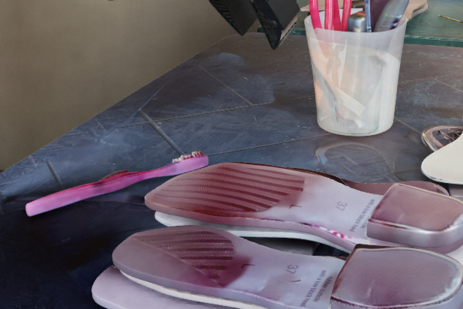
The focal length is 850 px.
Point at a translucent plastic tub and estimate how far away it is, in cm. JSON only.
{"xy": [373, 70], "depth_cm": 88.1}
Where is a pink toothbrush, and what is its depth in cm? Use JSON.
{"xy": [78, 193], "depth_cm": 76.5}
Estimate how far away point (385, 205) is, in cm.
60.8
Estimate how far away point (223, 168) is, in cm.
69.4
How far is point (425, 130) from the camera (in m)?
0.905
